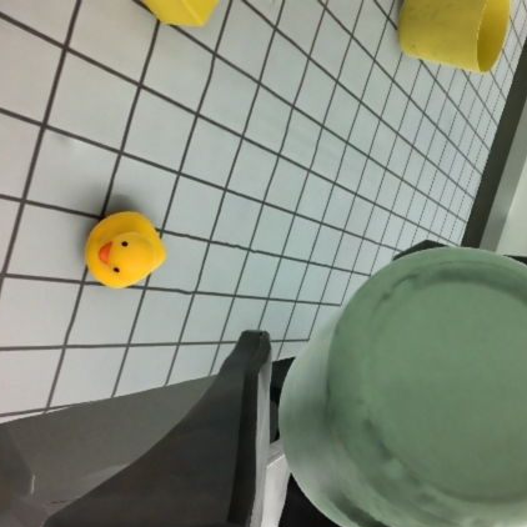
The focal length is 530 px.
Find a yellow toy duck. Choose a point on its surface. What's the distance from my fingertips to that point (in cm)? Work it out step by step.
Where the fingertips would meet: pixel (462, 357), depth: about 12.1 cm
Yellow toy duck: pixel (124, 264), depth: about 28.1 cm
Ahead = object depth - fingertip depth = 28.1 - 12.1 = 16.0 cm
Right of the fingertips: about -12.6 cm
Down from the fingertips: about -2.3 cm
Straight-line distance = sqrt(ahead^2 + right^2 + down^2) = sqrt(16.0^2 + (-12.6)^2 + (-2.3)^2) = 20.5 cm
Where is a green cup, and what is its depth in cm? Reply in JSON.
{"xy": [473, 340], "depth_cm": 10.6}
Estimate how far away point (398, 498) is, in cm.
9.7
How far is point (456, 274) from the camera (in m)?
0.11
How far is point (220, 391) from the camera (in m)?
0.09
